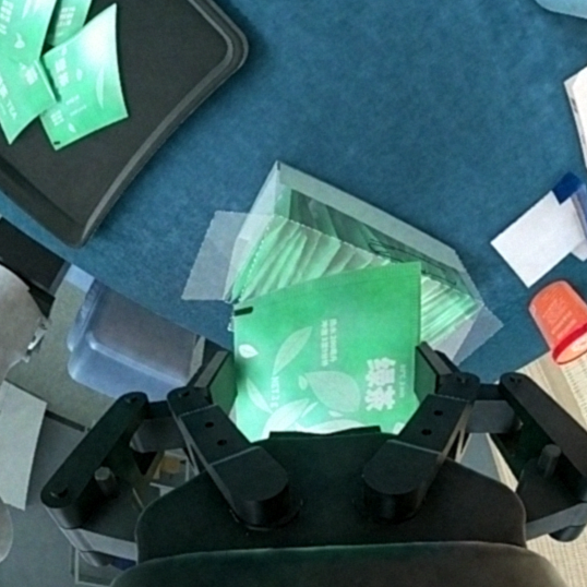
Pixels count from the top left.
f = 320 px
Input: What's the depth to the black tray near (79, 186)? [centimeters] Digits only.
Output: 27.5
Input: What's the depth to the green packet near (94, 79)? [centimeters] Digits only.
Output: 19.4
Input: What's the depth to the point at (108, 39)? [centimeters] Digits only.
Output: 17.2
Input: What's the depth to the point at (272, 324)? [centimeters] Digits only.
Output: 14.0
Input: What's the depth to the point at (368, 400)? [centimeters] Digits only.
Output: 13.8
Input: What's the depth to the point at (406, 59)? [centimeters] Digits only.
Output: 20.3
